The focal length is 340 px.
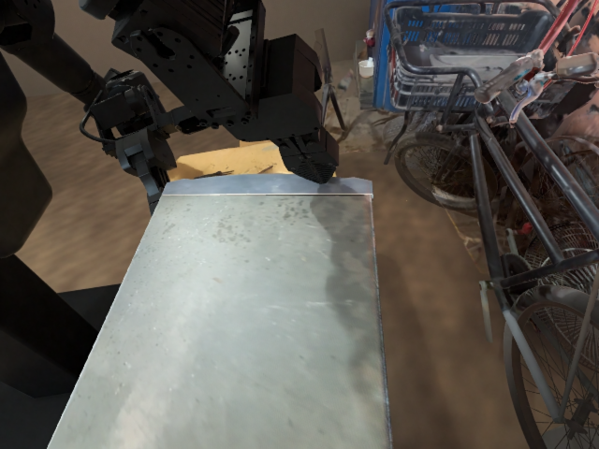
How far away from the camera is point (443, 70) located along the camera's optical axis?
1.058m

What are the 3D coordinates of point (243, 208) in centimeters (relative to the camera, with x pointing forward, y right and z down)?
(41.6, -6.8, -2.0)

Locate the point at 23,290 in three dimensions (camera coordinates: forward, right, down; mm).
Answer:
(753, -609, 146)

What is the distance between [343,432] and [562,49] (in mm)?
1436

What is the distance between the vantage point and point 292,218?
0.400 meters

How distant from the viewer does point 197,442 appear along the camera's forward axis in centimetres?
26.3

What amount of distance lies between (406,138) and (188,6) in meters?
1.529

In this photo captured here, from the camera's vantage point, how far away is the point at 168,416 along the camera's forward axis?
27.7 cm

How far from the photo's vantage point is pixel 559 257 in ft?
2.806

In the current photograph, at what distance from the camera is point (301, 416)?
10.59 inches

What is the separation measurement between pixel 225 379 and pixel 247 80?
240mm

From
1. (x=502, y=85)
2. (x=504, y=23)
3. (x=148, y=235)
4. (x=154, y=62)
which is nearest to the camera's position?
(x=154, y=62)

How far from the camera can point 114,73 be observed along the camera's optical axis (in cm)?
81.3

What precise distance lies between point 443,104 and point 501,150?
29.9 centimetres

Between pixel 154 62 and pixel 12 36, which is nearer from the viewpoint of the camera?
pixel 154 62

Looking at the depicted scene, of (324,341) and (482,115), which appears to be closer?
(324,341)

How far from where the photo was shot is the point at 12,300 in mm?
719
